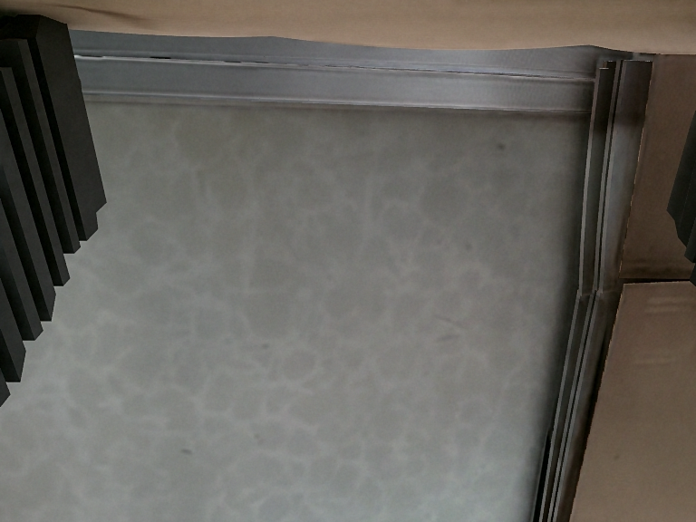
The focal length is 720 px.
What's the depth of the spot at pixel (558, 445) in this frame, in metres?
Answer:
about 0.261m
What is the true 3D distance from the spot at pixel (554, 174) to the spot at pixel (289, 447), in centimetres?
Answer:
about 12.7cm
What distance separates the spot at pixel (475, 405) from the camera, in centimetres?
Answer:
about 25.6cm
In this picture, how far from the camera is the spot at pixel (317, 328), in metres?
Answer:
about 0.231m
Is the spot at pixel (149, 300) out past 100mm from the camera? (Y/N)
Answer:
Y
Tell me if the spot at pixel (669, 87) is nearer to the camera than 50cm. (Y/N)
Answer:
Y
